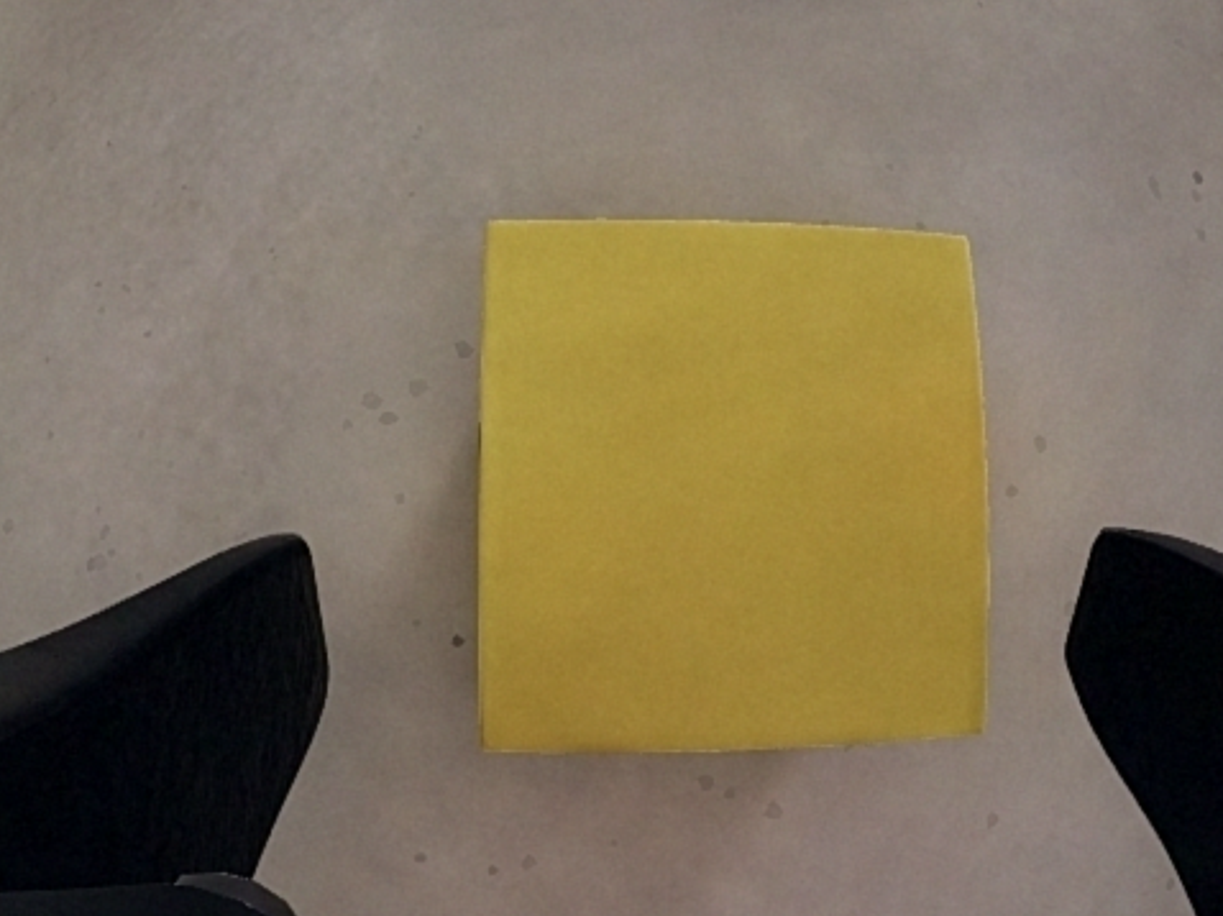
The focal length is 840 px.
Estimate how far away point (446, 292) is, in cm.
15.4
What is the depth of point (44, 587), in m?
0.150
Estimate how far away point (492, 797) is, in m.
0.148
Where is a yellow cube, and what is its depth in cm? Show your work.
Pixel: (692, 472)
Endpoints: (734, 223), (734, 749)
Size in pixels = 749 - 223 = 526 px
Real size ~ 6.0 cm
Distance = focal length * real size / size in pixels = 840 * 6.0 / 526 = 9.6 cm
